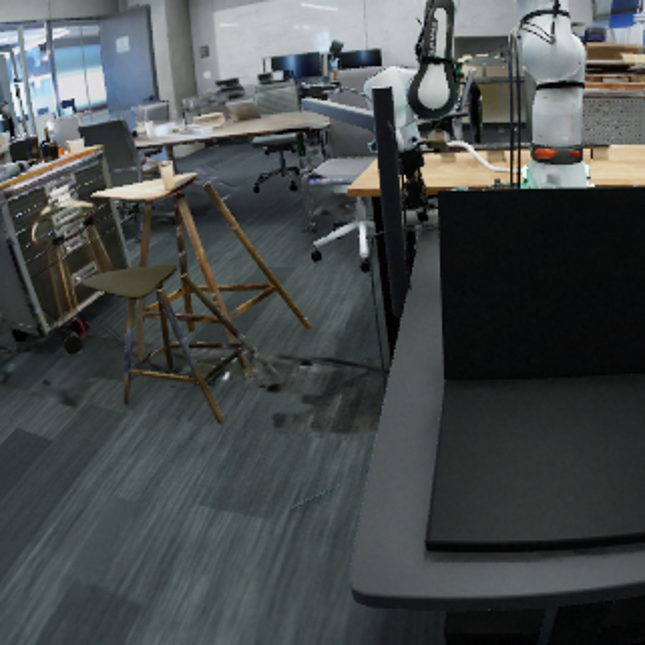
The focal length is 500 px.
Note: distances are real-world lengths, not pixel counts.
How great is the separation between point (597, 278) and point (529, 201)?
0.395ft

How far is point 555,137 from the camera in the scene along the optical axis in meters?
0.89

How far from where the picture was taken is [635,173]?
4.126 feet

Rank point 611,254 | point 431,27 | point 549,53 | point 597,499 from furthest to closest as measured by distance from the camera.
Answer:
point 431,27, point 549,53, point 611,254, point 597,499

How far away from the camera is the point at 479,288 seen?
546 millimetres

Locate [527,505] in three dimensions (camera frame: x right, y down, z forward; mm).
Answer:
(177, 175, 410)

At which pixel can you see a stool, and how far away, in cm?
(181, 181), 191.2 cm

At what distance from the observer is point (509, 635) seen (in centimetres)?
78.6

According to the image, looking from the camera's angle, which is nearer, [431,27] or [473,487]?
[473,487]

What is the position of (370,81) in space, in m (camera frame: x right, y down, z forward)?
(0.086, -0.502, 0.949)

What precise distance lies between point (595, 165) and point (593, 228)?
1146mm

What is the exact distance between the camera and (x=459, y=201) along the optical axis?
0.53 metres

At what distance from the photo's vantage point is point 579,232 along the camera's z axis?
490 mm

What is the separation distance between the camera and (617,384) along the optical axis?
1.674 feet

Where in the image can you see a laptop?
(533, 392)

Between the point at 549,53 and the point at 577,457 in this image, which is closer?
the point at 577,457

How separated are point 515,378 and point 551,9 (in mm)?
734

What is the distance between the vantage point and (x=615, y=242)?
1.573 feet

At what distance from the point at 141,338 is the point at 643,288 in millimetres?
2020
